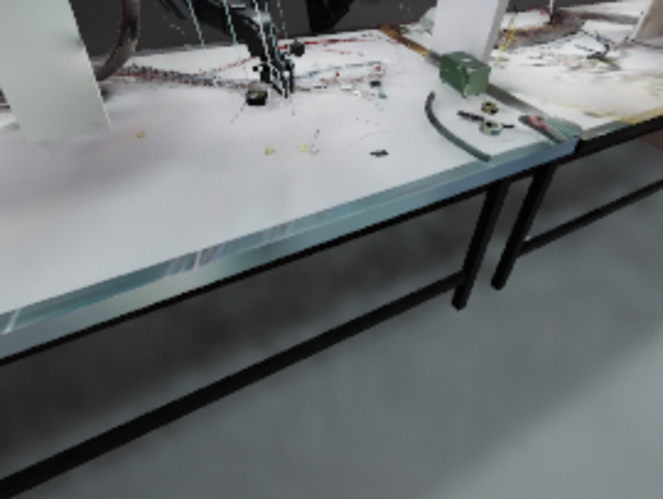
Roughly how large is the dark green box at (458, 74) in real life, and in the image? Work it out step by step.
True span: about 14.7 cm
Endpoints: (440, 74), (490, 74)
Span in pixels = 490 - 440 = 50 px
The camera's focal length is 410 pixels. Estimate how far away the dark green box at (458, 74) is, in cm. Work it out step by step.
Distance from the camera = focal length * true span / span in pixels = 410 * 14.7 / 50 = 120.5 cm
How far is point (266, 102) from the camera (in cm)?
104.4
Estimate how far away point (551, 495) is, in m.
1.067
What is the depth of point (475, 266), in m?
1.352
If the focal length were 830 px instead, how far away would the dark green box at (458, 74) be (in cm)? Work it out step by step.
Distance from the camera = focal length * true span / span in pixels = 830 * 14.7 / 50 = 244.0 cm
